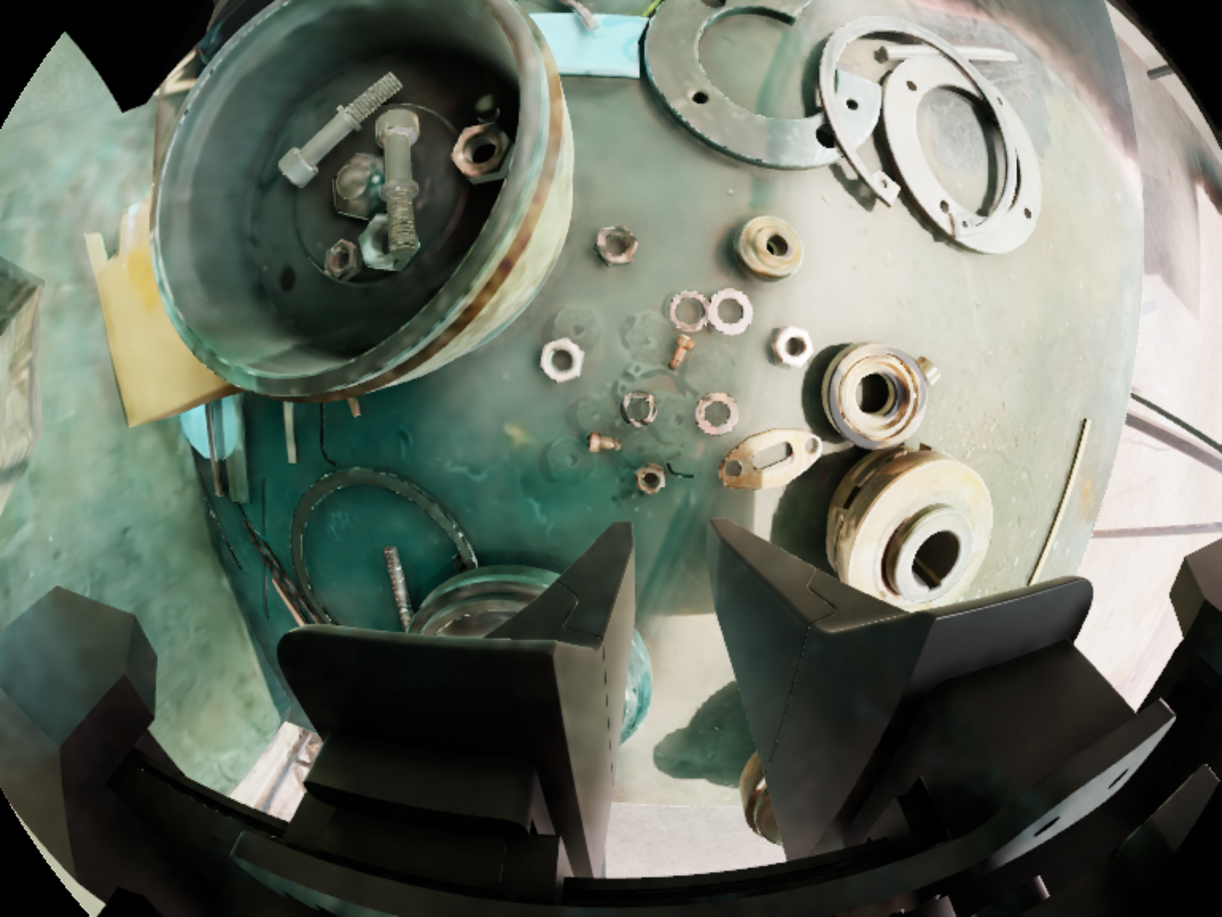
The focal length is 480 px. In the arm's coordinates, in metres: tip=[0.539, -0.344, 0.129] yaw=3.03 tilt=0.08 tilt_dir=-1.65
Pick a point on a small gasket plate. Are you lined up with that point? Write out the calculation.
Small gasket plate: at (769, 473)
Where the gripper would land: (655, 479)
Gap right in the image ≈ 0.038 m
Gap up in the image ≈ 0.001 m
Image right, in the arm's axes = (cos(yaw), sin(yaw)) = (cos(3.03), sin(3.03)) = (-0.994, 0.111)
Image up, in the arm's axes = (-sin(yaw), cos(yaw)) = (-0.111, -0.994)
Move = gap right * image right + gap up * image up = 0.038 * (-0.994, 0.111) + 0.001 * (-0.111, -0.994) = (-0.038, 0.003) m
Target = tip + move = (0.539, -0.344) + (-0.038, 0.003) = (0.501, -0.341) m
Distance to move = sqrt((-0.038)^2 + 0.003^2) = 0.038 m
Lined up (within 0.02 m)? 0.038 >= 0.02, so no
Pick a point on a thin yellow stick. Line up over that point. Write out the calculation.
Thin yellow stick: at (1047, 548)
Where the gripper would land: (655, 479)
Gap right in the image ≈ 0.193 m
Gap up in the image ≈ -0.043 m
Image right, in the arm's axes = (cos(yaw), sin(yaw)) = (cos(3.03), sin(3.03)) = (-0.994, 0.111)
Image up, in the arm's axes = (-sin(yaw), cos(yaw)) = (-0.111, -0.994)
Move = gap right * image right + gap up * image up = 0.193 * (-0.994, 0.111) + (-0.043) * (-0.111, -0.994) = (-0.187, 0.064) m
Target = tip + move = (0.539, -0.344) + (-0.187, 0.064) = (0.352, -0.280) m
Distance to move = sqrt((-0.187)^2 + 0.064^2) = 0.198 m
Lined up already (within 0.02 m)? 0.198 >= 0.02, so no
